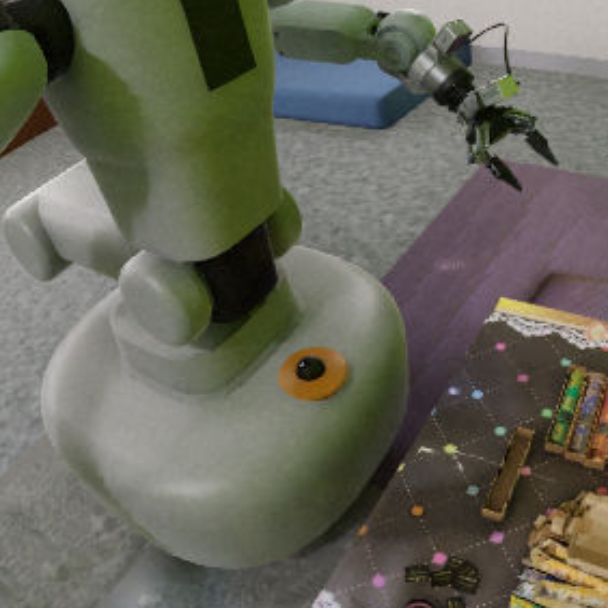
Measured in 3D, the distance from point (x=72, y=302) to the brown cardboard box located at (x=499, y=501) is 50 in.
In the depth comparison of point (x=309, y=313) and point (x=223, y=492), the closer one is point (x=223, y=492).
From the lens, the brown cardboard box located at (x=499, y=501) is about 25 in away.
